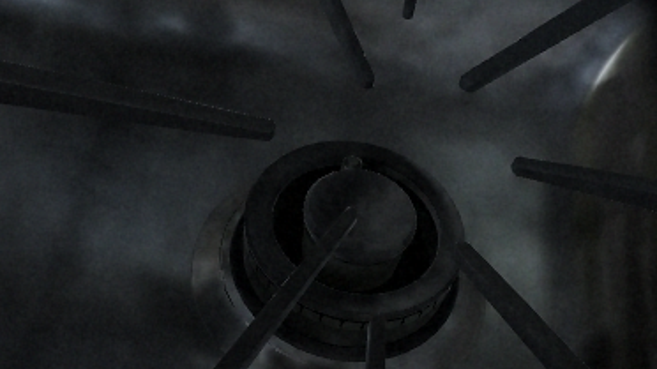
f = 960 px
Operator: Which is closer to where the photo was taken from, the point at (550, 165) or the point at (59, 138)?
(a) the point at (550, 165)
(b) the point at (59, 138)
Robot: a
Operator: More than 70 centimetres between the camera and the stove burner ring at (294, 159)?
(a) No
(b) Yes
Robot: a
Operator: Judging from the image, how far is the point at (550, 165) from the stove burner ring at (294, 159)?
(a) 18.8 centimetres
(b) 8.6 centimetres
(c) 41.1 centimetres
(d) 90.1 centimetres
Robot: b
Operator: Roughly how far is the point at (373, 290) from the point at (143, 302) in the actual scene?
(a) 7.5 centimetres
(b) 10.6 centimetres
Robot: a
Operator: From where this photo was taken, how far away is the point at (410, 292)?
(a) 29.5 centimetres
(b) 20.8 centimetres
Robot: a
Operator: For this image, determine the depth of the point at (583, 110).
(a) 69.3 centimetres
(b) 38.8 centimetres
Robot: b
